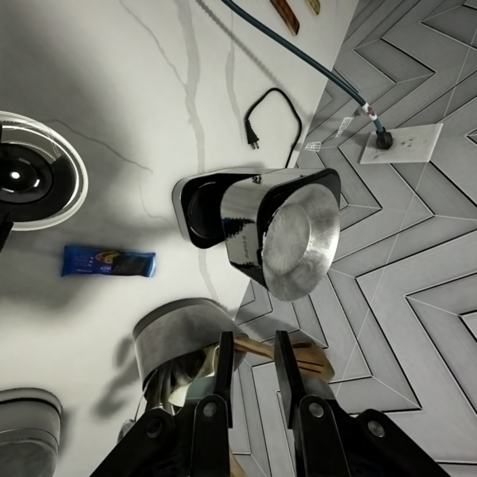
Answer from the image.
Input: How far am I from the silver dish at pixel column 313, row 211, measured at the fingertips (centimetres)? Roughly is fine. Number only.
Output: 19
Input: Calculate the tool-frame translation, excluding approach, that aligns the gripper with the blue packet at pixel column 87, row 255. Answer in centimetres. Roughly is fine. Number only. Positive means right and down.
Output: -25, 3
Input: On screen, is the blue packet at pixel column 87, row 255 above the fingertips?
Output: Yes.
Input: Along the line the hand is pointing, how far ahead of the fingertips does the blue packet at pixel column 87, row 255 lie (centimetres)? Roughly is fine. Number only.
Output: 21
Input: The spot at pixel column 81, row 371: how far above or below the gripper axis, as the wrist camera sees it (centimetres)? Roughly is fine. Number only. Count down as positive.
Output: 25
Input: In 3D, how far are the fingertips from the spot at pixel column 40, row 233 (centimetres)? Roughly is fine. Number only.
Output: 35
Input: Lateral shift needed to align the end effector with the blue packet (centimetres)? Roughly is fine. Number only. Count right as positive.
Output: -25
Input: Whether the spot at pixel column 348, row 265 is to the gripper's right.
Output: Yes.
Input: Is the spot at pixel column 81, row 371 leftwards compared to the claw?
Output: Yes.
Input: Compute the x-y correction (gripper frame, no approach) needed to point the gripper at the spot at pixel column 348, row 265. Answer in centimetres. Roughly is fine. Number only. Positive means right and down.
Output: 22, 9
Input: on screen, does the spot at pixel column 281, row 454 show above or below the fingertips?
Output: Below.
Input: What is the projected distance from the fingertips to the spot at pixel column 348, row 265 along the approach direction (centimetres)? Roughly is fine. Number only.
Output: 30
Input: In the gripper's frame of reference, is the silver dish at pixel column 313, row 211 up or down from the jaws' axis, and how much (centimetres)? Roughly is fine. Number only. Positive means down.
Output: -5
